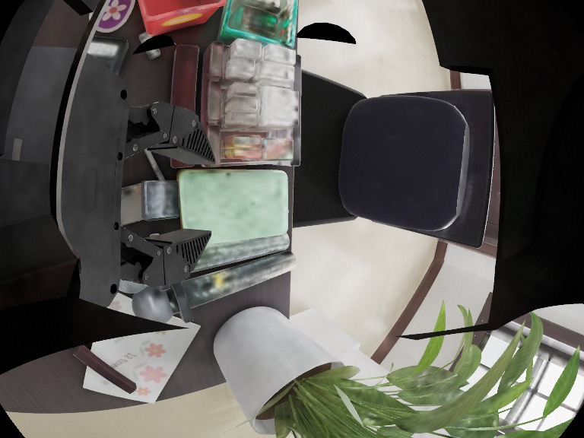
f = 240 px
1. Is the surface at x=113, y=135 set back farther from the camera than the small dark gray box at x=153, y=204? Yes or no?
No.
2. what depth is the pale green rectangular block at x=218, y=210 at
Roughly 26.2 cm.
3. Looking at this photo, is the gray ball-ended rod at x=252, y=272 or the potted plant at x=280, y=354 farther from where the picture was taken?
The gray ball-ended rod, I'd say.
